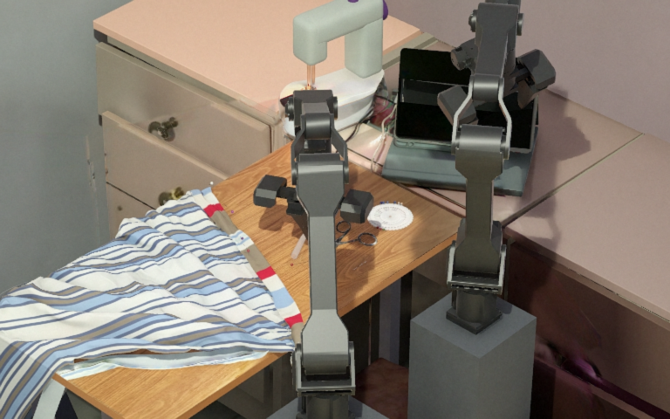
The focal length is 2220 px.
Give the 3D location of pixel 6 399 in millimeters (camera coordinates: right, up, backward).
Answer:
(-516, -298, -3491)

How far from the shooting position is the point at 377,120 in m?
3.982

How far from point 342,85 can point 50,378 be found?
88.1 cm

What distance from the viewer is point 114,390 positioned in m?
3.325

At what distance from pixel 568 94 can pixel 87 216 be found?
1.085 meters

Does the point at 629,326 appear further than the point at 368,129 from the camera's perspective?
No

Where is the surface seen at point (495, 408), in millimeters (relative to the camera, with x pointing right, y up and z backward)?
(253, -312, -3498)

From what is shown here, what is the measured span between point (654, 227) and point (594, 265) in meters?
0.156

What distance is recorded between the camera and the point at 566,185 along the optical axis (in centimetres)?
382.1

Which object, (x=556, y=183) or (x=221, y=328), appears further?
(x=556, y=183)

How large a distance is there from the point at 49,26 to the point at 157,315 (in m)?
1.034

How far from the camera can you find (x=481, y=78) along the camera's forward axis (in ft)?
10.550

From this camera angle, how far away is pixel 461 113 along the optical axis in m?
3.221

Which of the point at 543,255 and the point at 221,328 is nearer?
the point at 221,328

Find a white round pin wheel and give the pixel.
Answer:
[400,214]

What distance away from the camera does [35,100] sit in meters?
4.292

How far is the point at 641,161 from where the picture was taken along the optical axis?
12.686ft

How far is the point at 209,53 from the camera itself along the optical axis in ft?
13.677
